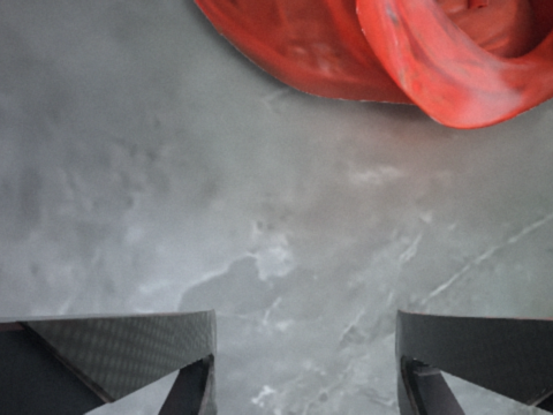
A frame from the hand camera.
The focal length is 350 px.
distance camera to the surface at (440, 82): 6.5 inches
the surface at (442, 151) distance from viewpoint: 8.1 inches
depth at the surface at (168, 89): 8.2 inches
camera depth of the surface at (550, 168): 8.0 inches
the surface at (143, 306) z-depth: 8.7 inches
